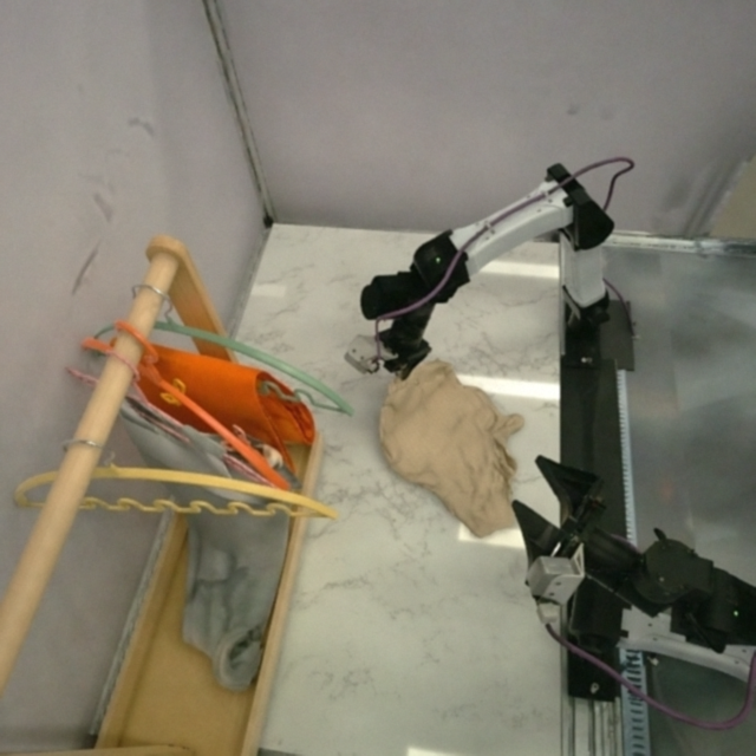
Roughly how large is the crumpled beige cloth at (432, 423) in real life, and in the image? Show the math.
Real size ~ 29.1 cm
Edge pixels: (388, 388), (511, 486)
Size in the image = sqrt((511 - 388)**2 + (486 - 388)**2) = 157 px
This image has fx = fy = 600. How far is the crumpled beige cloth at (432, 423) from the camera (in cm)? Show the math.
Depth = focal length * real size / size in the image = 600 * 29.1 / 157 = 111.2 cm
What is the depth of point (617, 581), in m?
0.71
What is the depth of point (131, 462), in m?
1.03
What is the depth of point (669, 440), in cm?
115.6
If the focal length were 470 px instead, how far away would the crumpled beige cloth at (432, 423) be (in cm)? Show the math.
Depth = focal length * real size / size in the image = 470 * 29.1 / 157 = 87.1 cm
